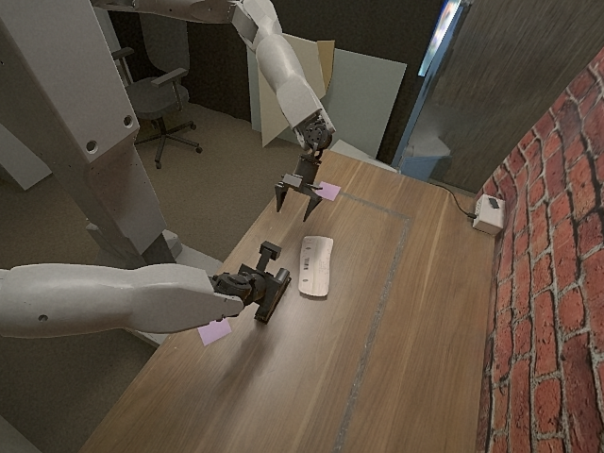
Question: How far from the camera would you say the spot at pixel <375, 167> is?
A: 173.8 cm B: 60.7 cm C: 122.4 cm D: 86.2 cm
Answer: C: 122.4 cm

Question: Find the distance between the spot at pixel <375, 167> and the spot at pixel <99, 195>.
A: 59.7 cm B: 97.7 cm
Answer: B: 97.7 cm

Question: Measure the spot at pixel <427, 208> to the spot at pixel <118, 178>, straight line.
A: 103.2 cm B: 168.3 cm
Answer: A: 103.2 cm

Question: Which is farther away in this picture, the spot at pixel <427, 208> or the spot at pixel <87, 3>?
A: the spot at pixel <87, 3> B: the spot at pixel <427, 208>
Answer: B: the spot at pixel <427, 208>

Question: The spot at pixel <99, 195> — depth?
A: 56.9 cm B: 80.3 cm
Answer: B: 80.3 cm

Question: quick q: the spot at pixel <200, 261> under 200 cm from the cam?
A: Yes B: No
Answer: A: Yes

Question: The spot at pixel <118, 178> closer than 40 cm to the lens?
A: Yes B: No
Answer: B: No

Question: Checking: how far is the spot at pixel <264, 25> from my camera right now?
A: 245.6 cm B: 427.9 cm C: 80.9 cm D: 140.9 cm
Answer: C: 80.9 cm

